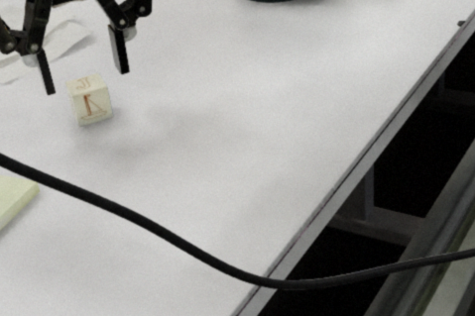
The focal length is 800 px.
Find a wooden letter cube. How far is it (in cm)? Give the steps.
Pixel: (87, 96)
Opposite edges: (83, 77), (96, 122)
Size in pixels = sqrt((96 - 83)^2 + (122 - 77)^2) = 47 px
Real size: about 3.9 cm
Depth = focal length * real size / size in pixels = 800 * 3.9 / 47 = 66.4 cm
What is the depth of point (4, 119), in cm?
68.8
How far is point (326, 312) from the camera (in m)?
1.52
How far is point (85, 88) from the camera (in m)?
0.65
